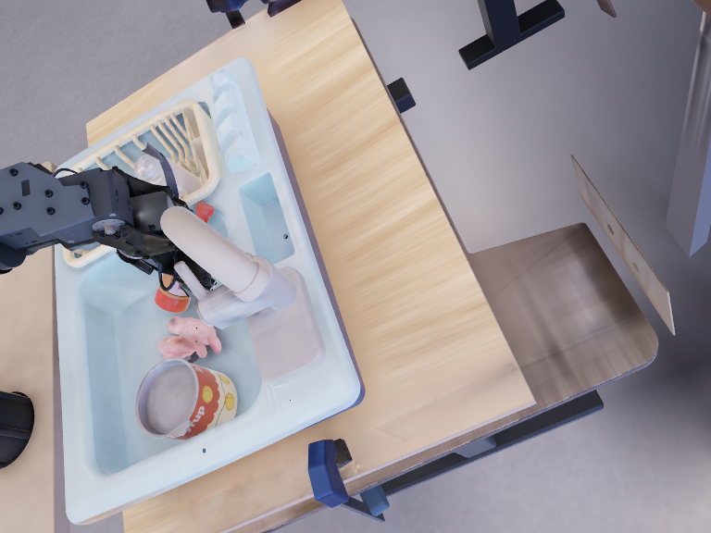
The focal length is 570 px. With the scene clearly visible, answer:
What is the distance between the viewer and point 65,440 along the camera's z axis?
0.497m

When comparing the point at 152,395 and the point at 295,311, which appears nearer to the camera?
the point at 295,311

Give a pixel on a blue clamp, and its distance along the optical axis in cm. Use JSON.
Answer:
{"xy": [329, 482], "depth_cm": 43.2}

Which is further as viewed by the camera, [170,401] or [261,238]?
[261,238]

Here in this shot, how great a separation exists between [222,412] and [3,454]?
34.1 centimetres

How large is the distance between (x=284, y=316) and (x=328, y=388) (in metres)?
0.066

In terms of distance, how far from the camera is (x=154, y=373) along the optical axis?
492mm

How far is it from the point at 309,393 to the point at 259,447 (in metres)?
0.057

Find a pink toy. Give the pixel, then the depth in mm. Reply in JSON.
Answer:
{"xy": [177, 346], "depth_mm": 536}

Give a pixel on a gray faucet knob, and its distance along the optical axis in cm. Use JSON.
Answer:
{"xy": [180, 270], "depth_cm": 41.8}

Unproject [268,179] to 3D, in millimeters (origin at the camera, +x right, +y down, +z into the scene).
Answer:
(-81, -81, 532)

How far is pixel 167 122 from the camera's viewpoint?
1.971ft

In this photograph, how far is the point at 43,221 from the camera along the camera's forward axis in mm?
360

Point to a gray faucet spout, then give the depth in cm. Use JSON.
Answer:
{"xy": [191, 236], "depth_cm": 30.3}

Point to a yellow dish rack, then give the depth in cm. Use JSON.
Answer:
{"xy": [199, 141], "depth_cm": 57.0}

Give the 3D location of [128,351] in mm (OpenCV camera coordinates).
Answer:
(-230, 86, 582)

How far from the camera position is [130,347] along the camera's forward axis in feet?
1.911

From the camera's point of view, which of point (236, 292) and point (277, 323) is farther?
point (277, 323)

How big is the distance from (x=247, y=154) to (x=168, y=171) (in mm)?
85

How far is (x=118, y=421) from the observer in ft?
1.759

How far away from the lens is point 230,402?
1.632ft

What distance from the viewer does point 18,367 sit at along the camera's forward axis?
72.0cm
